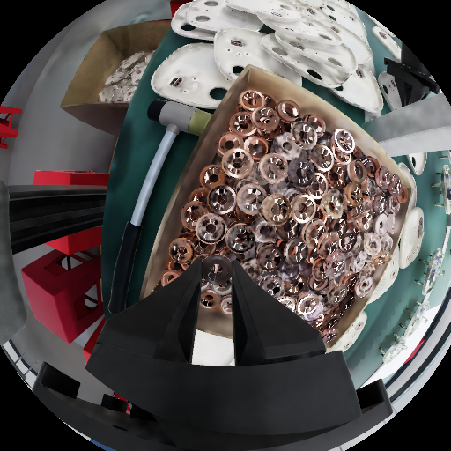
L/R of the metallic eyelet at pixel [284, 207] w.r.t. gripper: Right.
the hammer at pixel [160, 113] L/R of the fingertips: Left.
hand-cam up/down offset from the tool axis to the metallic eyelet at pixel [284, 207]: 4 centimetres up.
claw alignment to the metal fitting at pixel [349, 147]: 10 centimetres right, 8 centimetres up.
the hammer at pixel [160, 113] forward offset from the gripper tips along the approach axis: 8 centimetres.
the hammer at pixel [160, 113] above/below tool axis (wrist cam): 11 centimetres up.
